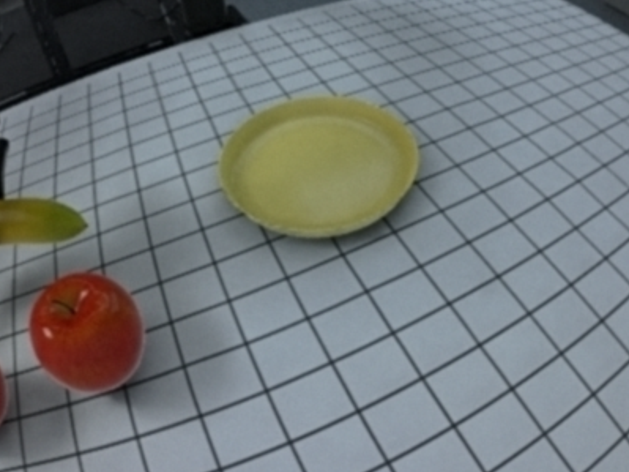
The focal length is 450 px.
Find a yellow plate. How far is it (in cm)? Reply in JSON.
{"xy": [287, 188], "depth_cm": 40.5}
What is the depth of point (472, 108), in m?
0.479
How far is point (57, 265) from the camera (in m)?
0.360
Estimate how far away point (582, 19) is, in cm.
65.0
